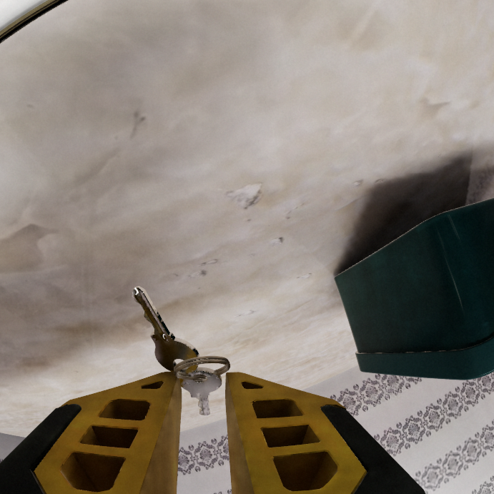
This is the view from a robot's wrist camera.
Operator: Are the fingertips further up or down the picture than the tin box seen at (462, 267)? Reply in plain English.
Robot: The fingertips are further down in the picture.
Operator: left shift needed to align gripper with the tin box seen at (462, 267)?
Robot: no
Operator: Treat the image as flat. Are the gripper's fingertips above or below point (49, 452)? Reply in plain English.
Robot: In the image, the gripper's fingertips are above point (49, 452).
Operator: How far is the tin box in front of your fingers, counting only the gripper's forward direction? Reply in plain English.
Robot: The fingertips would draw even with the tin box after a forward move of 20mm.
